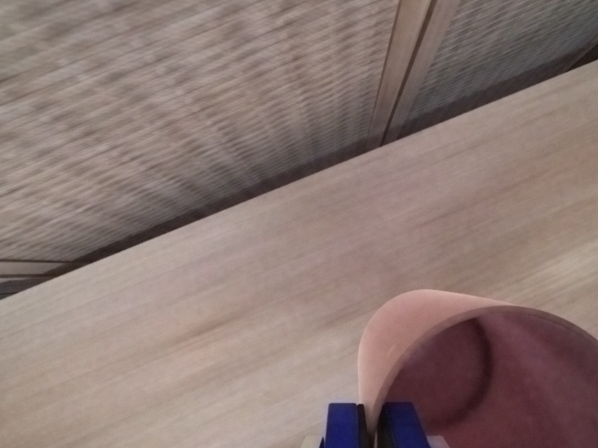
Which is farther away in this picture, the point at column 258, row 68 or the point at column 499, row 431?
point at column 258, row 68
Which sits in front relative to the camera, the point at column 53, row 134 or the point at column 447, row 277?
point at column 53, row 134
Estimate depth: the point at column 224, row 245. Use centimeters.
29.9
Determine whether the point at column 225, row 205 or the point at column 407, row 291 is closer to the camera.
point at column 407, row 291
